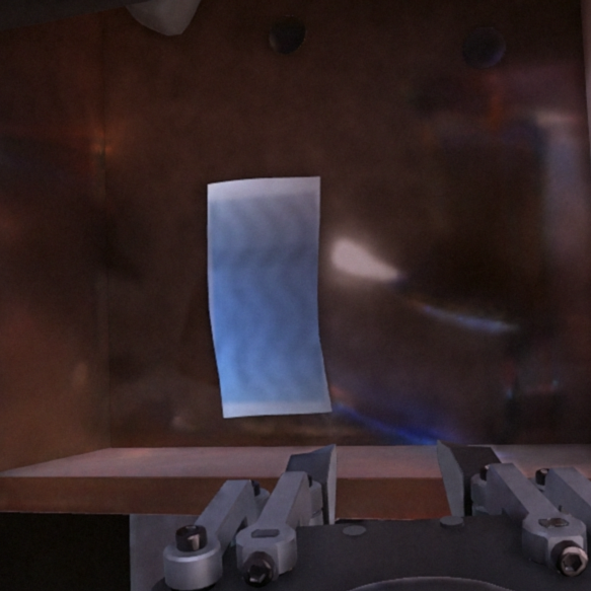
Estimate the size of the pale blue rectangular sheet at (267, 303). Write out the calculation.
True span ≈ 14.6 cm
Edges: (261, 178), (273, 414)
Span in pixels = √((273 - 261)² + (414 - 178)²) = 236 px
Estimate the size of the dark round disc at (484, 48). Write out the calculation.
True span ≈ 2.5 cm
Edges: (462, 48), (505, 48)
Span in pixels = 505 - 462 = 43 px
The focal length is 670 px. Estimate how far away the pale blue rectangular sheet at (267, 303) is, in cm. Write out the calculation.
Depth = focal length × true span / span in pixels = 670 × 14.6 / 236 = 41.4 cm
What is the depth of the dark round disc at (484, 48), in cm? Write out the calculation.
Depth = focal length × true span / span in pixels = 670 × 2.5 / 43 = 39.0 cm
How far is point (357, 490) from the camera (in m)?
0.289
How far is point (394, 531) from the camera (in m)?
0.136
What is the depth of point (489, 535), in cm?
13.0
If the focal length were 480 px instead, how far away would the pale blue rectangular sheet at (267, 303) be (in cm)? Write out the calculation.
Depth = focal length × true span / span in pixels = 480 × 14.6 / 236 = 29.7 cm
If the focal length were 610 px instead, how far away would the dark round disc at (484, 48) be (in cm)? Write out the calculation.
Depth = focal length × true span / span in pixels = 610 × 2.5 / 43 = 35.5 cm
